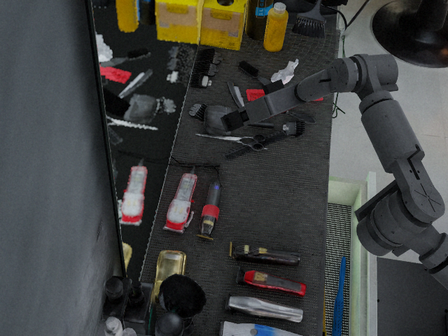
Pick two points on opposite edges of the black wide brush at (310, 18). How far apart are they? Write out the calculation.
Actual span ≈ 8.4 cm
Endpoints: (296, 18), (326, 19)
Apparent span = sqrt((326 - 296)^2 + (19 - 18)^2) = 30 px
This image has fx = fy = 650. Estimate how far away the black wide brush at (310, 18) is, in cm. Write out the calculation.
Distance = focal length * actual span / apparent span = 650 * 8.4 / 30 = 182.0 cm
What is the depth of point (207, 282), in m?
1.395
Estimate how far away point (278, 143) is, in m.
1.647
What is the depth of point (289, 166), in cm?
160.8
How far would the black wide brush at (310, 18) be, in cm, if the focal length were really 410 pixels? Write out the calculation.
Distance = focal length * actual span / apparent span = 410 * 8.4 / 30 = 114.8 cm
